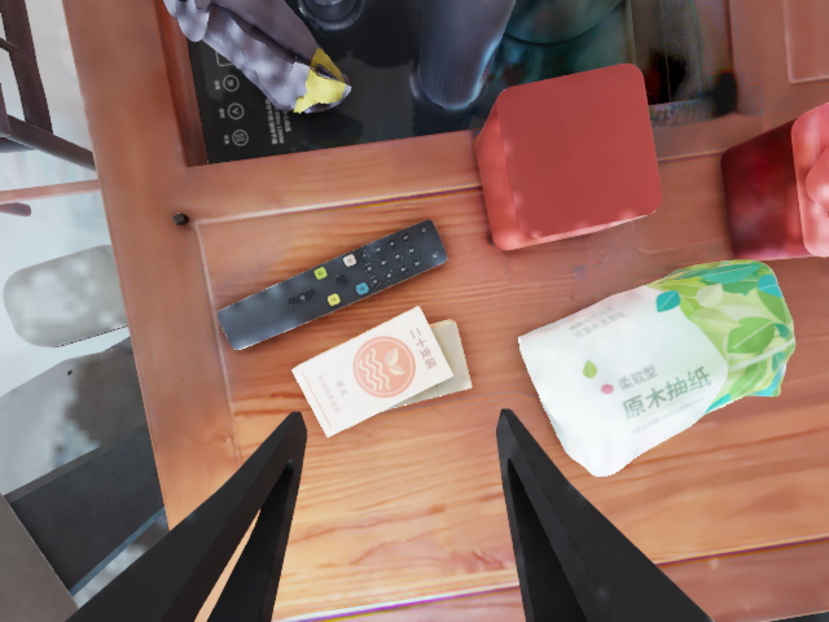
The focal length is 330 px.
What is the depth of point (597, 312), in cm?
22.7
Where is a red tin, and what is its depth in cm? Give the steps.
Position in the image: (560, 138)
Edge pixels: (551, 77), (583, 234)
Size in the image = √((583 − 551)² + (234 − 77)²) = 160 px
Physical size ≈ 9.6 cm
Depth = focal length × physical size ÷ size in the image = 330 × 9.6 ÷ 160 = 19.8 cm
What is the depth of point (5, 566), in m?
0.29
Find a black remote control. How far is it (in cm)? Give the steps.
Position in the image: (362, 267)
Edge pixels: (224, 331), (440, 239)
Size in the image = √((440 − 224)² + (331 − 239)²) = 235 px
Physical size ≈ 17.7 cm
Depth = focal length × physical size ÷ size in the image = 330 × 17.7 ÷ 235 = 24.9 cm
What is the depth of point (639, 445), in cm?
21.1
